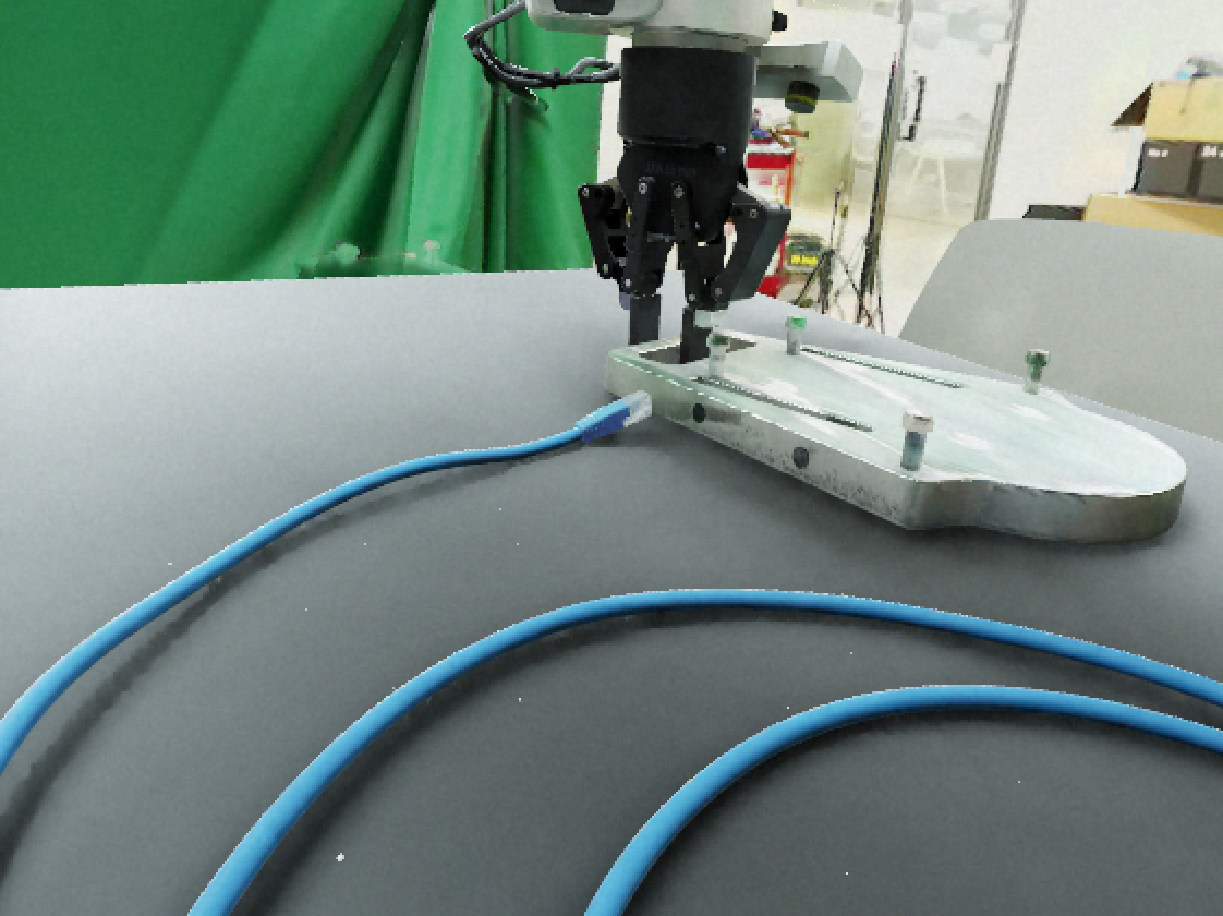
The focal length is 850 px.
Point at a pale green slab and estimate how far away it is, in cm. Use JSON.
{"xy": [1019, 459], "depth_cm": 35.9}
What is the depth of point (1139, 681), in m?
0.252
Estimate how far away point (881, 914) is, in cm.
17.0
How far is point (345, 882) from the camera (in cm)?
16.9
